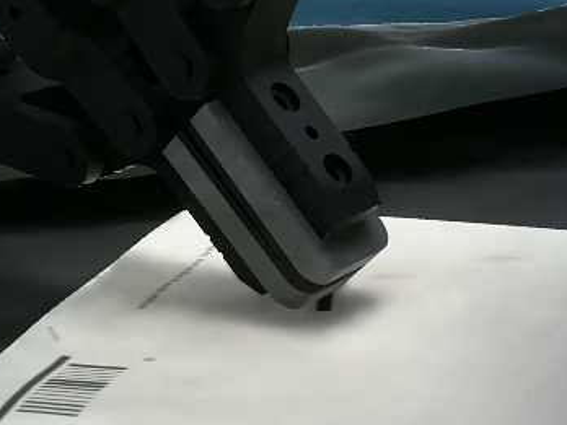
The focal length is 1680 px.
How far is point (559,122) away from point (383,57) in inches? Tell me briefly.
That's roughly 2.3 inches.
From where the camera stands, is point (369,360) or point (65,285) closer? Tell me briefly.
The nearer one is point (369,360).
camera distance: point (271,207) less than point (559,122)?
yes
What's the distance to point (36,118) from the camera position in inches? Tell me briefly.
It's roughly 12.6 inches from the lens.
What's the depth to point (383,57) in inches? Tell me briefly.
Somewhere near 17.7 inches.
